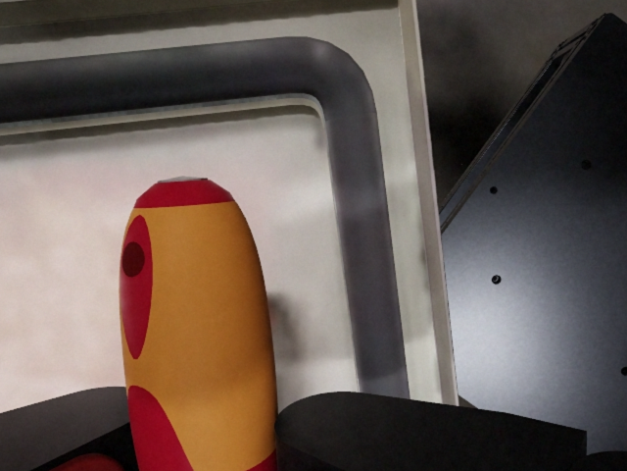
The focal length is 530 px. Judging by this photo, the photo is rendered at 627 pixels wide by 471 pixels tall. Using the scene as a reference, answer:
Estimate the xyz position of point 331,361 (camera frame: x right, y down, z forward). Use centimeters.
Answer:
(0.6, 4.2, 17.4)

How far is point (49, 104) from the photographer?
6.04 inches

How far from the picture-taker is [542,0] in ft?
3.389

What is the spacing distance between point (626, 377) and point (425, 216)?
2.280ft

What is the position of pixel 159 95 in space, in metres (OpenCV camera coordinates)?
(-0.044, -0.040, 0.155)

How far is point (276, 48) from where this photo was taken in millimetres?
156

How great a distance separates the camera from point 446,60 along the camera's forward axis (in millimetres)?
1067

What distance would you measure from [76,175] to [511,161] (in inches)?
24.59

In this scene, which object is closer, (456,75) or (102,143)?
(102,143)

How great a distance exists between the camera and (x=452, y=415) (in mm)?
101

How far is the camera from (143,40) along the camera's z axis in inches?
6.46

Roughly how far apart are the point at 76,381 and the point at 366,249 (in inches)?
3.99

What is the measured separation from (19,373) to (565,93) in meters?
0.689

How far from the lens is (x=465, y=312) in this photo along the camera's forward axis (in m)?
0.719

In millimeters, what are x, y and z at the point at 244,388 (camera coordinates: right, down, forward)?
(-12, 27, 94)

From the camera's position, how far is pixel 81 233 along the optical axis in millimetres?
167

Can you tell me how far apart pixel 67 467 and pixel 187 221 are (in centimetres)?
4.9

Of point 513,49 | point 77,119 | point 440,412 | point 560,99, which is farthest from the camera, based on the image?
point 513,49

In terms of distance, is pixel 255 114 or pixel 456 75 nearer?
pixel 255 114

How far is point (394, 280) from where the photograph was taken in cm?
16.3

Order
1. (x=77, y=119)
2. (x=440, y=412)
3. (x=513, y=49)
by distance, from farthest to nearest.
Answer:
(x=513, y=49), (x=77, y=119), (x=440, y=412)

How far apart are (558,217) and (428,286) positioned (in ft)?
1.941

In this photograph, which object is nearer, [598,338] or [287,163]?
[287,163]
